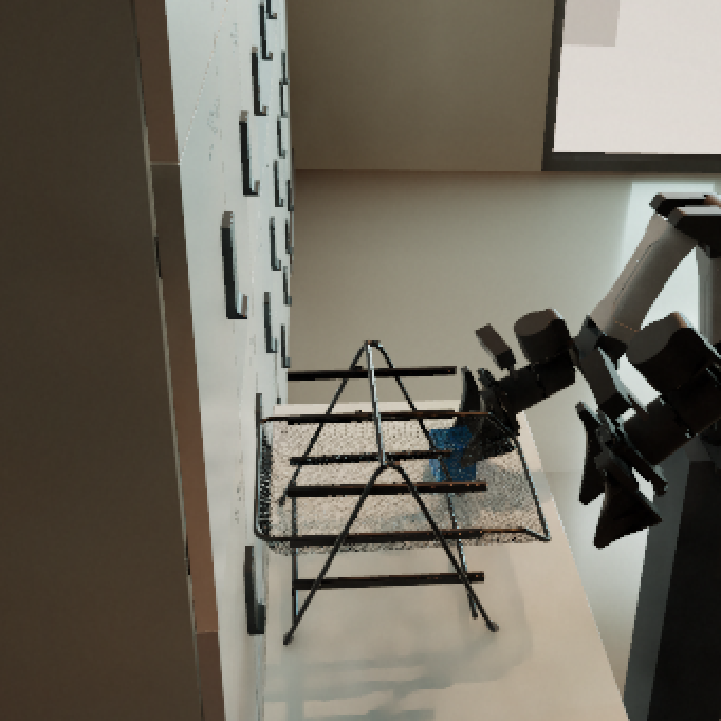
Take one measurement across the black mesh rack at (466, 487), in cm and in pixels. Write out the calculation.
True size ≈ 35.3 cm
Edge pixels: (254, 497), (532, 480)
Size in pixels = √((532 - 254)² + (497 - 480)²) = 279 px
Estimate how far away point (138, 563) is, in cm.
96.8
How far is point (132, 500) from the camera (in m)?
0.936
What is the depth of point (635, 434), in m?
1.153
